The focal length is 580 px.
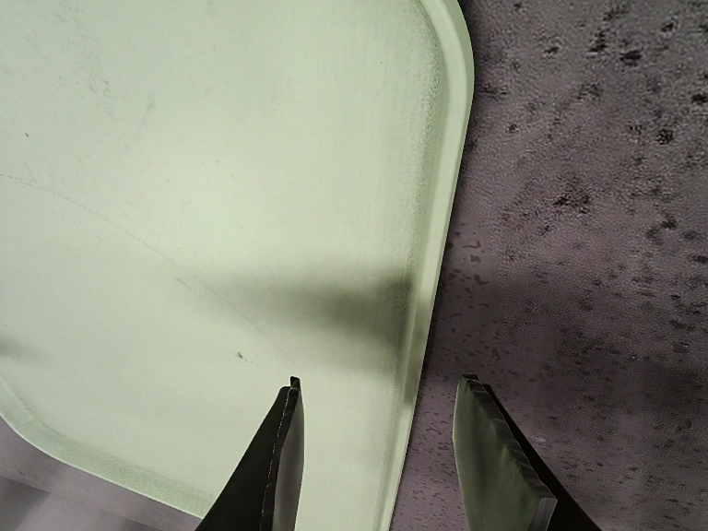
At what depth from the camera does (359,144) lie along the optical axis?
0.14 m

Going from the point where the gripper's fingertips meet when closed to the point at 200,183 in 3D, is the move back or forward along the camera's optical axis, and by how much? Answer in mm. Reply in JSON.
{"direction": "forward", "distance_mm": 26}

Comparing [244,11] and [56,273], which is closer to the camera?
[244,11]

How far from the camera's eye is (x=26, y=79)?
0.540 ft

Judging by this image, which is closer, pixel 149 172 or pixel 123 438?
pixel 149 172

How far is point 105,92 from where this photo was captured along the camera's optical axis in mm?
157

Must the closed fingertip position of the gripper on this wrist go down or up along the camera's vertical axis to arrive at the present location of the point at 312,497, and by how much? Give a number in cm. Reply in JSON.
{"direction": "down", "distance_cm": 9.5}

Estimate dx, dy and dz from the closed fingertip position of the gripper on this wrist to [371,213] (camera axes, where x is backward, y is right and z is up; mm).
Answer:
(-10, -1, 47)

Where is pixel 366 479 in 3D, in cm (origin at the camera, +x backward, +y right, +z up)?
(-27.9, 0.6, -10.3)

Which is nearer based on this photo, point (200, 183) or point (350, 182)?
point (350, 182)

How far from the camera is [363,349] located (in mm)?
201

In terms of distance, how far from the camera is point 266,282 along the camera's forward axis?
0.19 meters

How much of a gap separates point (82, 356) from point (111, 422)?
0.08 m

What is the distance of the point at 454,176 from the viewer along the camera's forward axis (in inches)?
4.82

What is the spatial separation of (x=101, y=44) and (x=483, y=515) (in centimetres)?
14.1

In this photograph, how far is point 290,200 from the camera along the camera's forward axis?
0.16 metres

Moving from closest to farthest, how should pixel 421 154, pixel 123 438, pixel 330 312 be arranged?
pixel 421 154, pixel 330 312, pixel 123 438

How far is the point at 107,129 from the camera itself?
6.59 inches

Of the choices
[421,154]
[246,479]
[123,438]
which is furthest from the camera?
[123,438]

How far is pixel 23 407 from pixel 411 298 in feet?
1.11

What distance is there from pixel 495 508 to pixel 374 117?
85mm

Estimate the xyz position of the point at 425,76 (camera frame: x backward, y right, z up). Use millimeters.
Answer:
(-121, 15, 39)

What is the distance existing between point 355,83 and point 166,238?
9.7 cm

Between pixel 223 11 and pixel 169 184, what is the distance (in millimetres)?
63

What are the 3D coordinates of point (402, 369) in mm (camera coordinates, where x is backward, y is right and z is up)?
(-195, 16, -35)

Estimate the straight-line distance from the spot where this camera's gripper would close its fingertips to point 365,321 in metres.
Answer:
0.05

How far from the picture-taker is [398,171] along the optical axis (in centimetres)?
14.1
